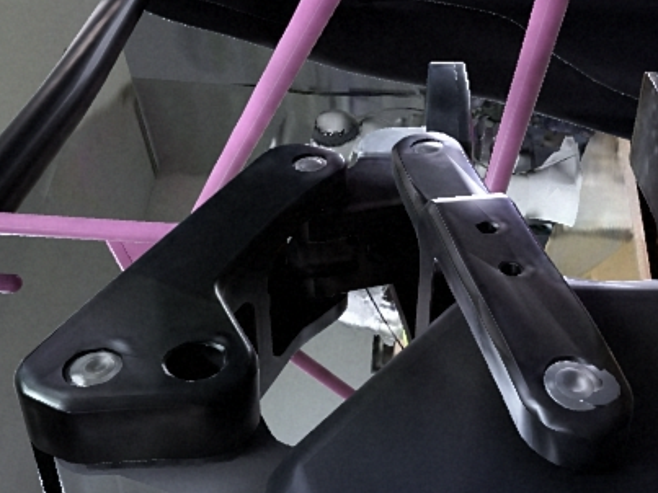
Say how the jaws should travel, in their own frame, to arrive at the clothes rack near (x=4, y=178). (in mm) Left: 180mm, then down: 75mm, then forward: 105mm.
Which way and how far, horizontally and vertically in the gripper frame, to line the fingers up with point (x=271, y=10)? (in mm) Left: 126mm, then down: 100mm.
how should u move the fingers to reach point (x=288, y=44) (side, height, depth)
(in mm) Left: 56mm, then up: 10mm, then forward: 13mm.
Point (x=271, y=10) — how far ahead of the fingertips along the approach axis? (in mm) About 378mm.
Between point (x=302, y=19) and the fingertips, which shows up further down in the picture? The fingertips.
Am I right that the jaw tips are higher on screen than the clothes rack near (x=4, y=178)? Yes.
